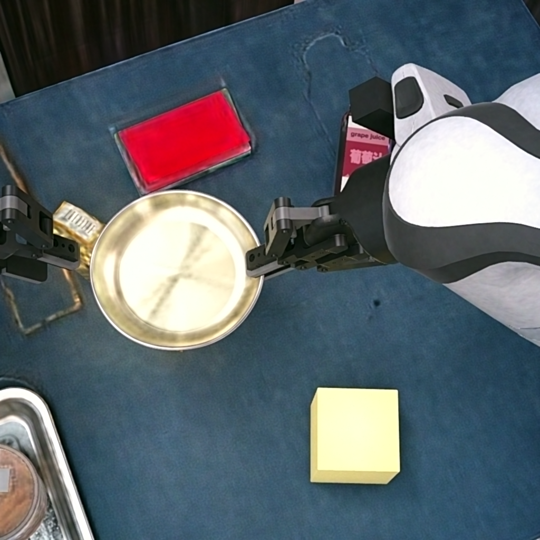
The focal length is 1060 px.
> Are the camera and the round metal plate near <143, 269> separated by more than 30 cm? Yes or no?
Yes
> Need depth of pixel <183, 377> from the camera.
The depth is 98.2 cm.
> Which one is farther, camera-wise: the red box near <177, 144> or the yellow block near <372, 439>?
My answer is the red box.
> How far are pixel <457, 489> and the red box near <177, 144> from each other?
~42.3 cm
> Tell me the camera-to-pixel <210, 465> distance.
It's roughly 95.6 cm from the lens.
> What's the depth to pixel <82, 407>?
Roughly 96.8 cm.
